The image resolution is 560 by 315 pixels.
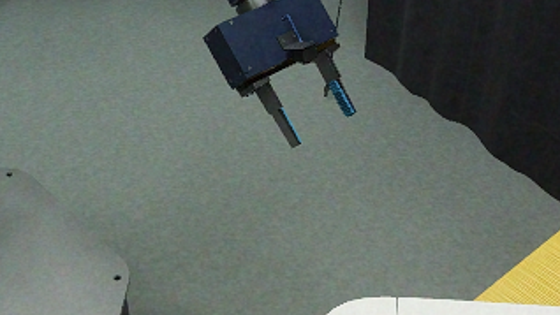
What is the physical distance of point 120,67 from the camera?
2.603 meters

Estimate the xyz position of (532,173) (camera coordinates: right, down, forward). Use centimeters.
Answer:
(68.7, 4.3, 213.0)

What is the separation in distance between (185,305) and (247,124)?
718mm

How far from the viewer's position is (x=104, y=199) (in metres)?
2.078

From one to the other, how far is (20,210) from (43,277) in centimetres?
18.2

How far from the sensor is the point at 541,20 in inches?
74.85

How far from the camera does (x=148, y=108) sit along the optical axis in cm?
241.6

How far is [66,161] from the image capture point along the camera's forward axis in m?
2.207

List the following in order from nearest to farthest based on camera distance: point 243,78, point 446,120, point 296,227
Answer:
point 243,78 → point 296,227 → point 446,120

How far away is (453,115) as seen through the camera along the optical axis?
7.707 ft

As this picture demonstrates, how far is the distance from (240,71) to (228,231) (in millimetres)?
1087

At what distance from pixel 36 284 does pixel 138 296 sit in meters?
0.538

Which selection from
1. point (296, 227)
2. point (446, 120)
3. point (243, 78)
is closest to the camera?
point (243, 78)

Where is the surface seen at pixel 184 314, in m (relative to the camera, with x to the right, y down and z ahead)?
(-0.213, 0.348, 1.770)

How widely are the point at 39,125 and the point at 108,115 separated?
0.649ft

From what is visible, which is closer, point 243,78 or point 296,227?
point 243,78

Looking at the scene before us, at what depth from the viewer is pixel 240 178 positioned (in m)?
2.149

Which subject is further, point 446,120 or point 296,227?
point 446,120

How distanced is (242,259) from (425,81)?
889 millimetres

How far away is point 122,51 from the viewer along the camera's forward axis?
8.807 ft

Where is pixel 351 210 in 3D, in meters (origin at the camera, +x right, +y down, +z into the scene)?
(0.185, 0.137, 2.047)

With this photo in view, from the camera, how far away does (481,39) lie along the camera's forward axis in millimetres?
2165
